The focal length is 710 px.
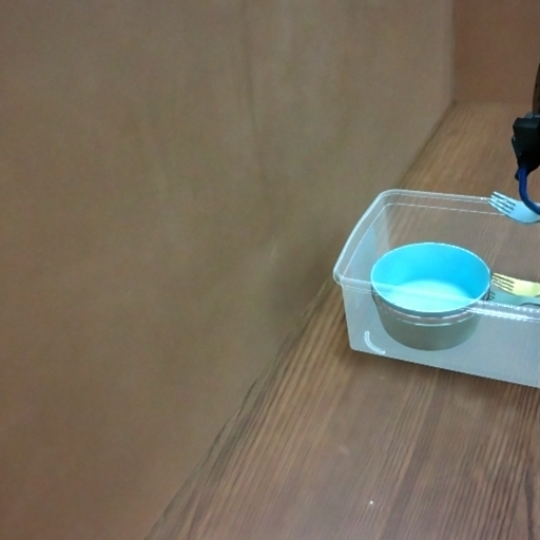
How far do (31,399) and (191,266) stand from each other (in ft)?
0.587

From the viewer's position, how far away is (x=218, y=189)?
0.581 m

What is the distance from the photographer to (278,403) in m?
0.685

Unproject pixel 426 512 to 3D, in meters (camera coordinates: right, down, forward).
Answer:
(0.126, 0.195, 0.567)

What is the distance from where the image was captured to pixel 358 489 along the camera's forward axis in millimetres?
592

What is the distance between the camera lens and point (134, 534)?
0.561m

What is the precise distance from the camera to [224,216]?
0.597m

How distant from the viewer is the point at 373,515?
1.872ft

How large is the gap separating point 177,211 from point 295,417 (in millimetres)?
246

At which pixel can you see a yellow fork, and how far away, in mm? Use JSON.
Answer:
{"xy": [534, 291], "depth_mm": 767}

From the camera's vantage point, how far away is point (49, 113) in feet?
1.310

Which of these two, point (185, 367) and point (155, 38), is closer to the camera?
point (155, 38)

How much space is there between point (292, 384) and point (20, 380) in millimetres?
337

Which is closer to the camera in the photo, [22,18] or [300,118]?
[22,18]

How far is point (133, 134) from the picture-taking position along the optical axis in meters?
0.470

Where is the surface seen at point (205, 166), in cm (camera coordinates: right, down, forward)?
(-5.1, -8.2, 55.6)

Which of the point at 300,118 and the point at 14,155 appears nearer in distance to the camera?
the point at 14,155

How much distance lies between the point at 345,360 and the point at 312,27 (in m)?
0.332
